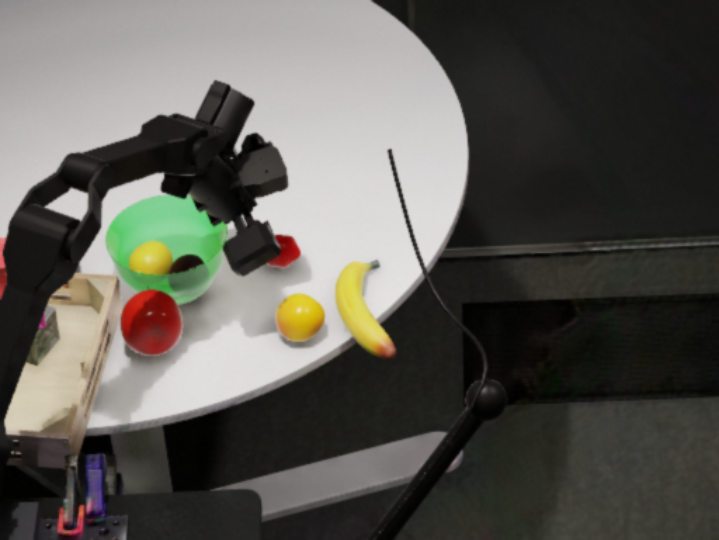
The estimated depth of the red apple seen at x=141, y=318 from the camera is 10 ft.
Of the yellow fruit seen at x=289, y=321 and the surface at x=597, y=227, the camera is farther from the surface at x=597, y=227.
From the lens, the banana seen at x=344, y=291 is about 10 ft away.
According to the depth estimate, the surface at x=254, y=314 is 11 ft from the camera.
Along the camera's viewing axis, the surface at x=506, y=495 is 13 ft out.
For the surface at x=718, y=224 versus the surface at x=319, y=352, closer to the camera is the surface at x=319, y=352.
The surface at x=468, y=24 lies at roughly 13 ft from the camera.
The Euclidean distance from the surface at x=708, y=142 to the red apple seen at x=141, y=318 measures 5 ft.
